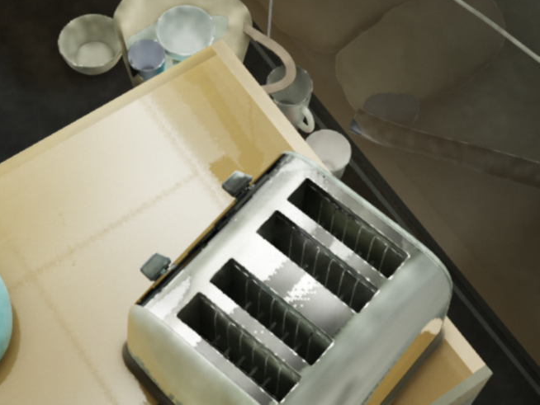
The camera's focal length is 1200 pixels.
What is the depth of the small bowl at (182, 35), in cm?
233.5
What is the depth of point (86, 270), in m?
1.411
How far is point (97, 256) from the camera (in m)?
1.419
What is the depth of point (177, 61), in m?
2.324
